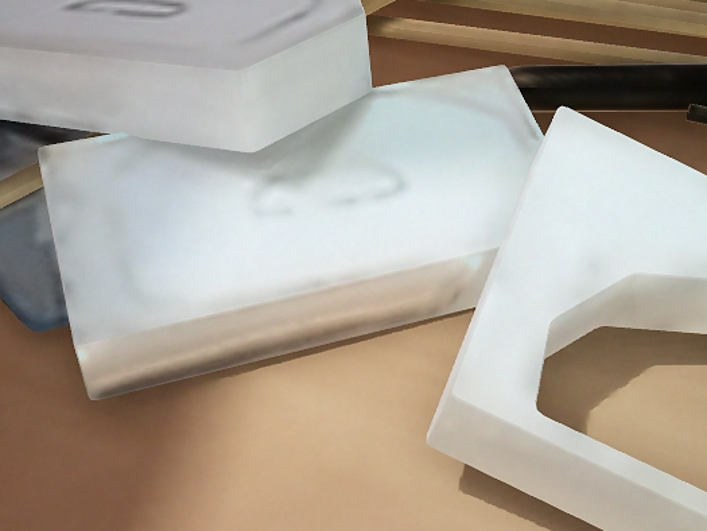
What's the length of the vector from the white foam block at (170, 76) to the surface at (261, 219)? around 2.8 centimeters
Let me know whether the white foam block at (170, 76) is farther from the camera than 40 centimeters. no
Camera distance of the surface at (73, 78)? around 18.7 centimeters
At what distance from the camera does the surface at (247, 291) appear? around 16.8 centimeters
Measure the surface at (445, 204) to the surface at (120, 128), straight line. around 5.7 centimeters
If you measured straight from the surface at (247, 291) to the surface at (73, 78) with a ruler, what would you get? around 5.1 centimeters
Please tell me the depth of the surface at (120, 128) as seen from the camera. around 18.9 centimeters
